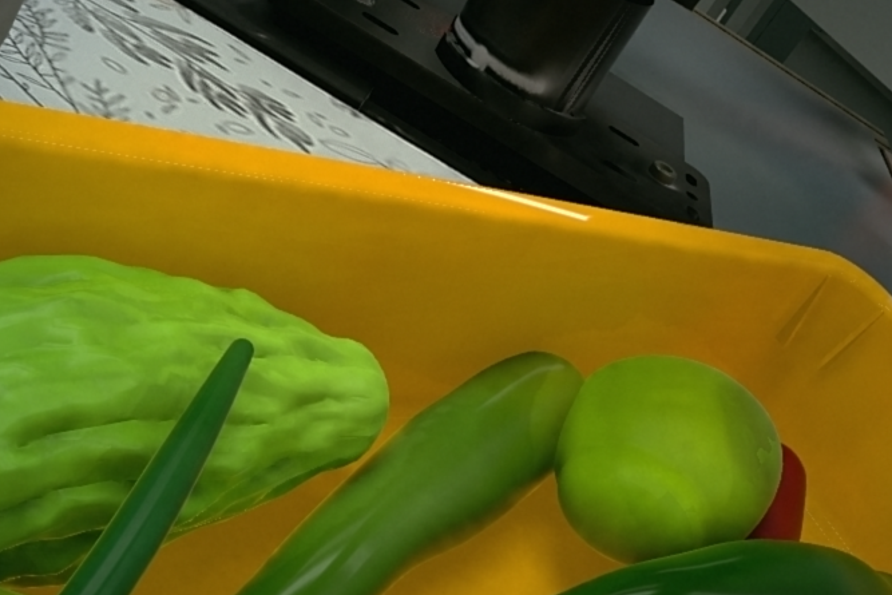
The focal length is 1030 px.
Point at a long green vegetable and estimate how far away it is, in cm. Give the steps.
Location: (423, 483)
Edge pixels: (351, 472), (424, 562)
Span in the image = sqrt((424 - 351)^2 + (562 - 472)^2) = 116 px
Physical span ≈ 2.3 cm
Depth = focal length * physical span / span in the image = 1030 * 2.3 / 116 = 20.4 cm
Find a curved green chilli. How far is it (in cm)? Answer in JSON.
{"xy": [793, 588], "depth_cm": 20.1}
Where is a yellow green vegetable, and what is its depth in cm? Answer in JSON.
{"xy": [685, 424], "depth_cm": 22.8}
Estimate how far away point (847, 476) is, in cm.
31.7
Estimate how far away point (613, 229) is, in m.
0.25
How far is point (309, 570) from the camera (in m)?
0.18
